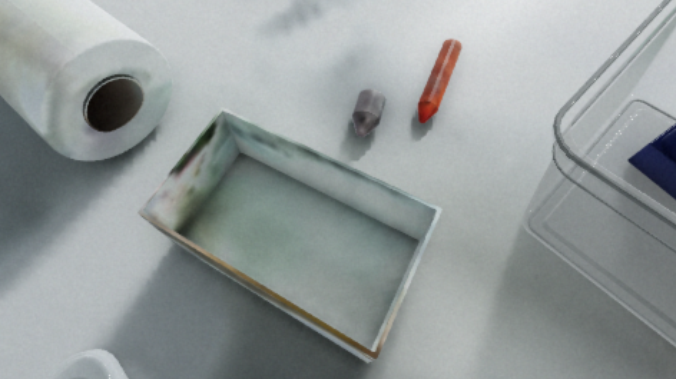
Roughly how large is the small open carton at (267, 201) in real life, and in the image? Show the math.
True size ≈ 15.8 cm
Opposite edges: (186, 150), (407, 288)
Size in pixels = √((407 - 186)² + (288 - 150)²) = 261 px
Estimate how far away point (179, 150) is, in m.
0.317
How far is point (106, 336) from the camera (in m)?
0.252
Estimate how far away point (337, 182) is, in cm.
25.8
